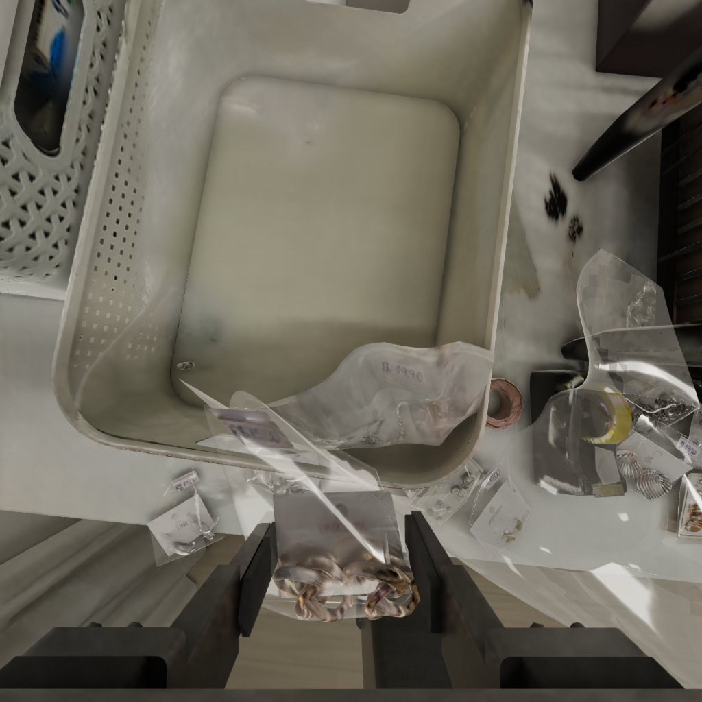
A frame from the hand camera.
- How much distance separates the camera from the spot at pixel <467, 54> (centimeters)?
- 26.9 cm
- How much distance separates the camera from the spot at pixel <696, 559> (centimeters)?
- 29.0 cm
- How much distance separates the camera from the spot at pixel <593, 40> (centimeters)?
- 32.6 cm
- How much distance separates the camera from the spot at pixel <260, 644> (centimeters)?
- 134.7 cm
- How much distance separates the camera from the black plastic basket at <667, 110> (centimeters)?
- 22.2 cm
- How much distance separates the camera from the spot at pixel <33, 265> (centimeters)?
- 18.6 cm
